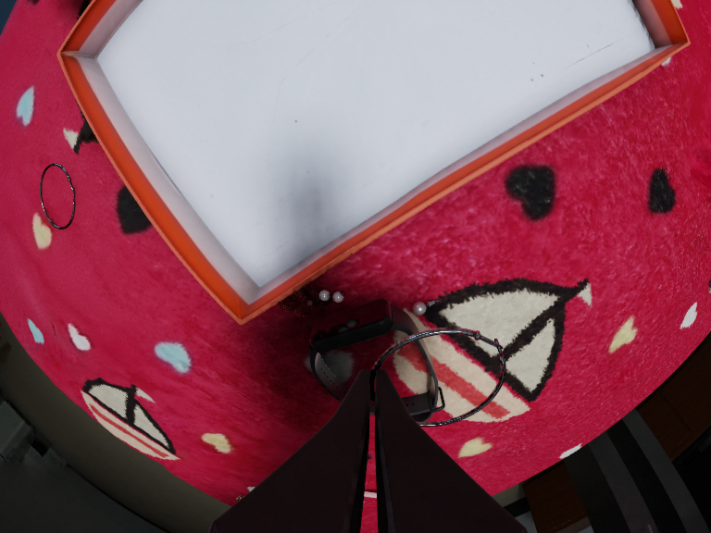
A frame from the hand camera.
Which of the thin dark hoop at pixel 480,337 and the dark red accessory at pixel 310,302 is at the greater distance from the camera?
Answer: The dark red accessory.
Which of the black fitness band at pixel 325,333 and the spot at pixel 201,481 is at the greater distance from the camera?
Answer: The spot at pixel 201,481.
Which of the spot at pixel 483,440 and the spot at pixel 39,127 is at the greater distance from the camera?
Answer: The spot at pixel 483,440.
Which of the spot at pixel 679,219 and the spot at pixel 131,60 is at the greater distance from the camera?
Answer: The spot at pixel 679,219.
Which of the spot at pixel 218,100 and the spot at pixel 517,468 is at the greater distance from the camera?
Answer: The spot at pixel 517,468.
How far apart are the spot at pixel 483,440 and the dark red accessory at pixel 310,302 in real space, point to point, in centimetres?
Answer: About 19.9 centimeters.
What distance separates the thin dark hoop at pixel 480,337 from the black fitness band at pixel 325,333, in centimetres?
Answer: About 8.6 centimeters.
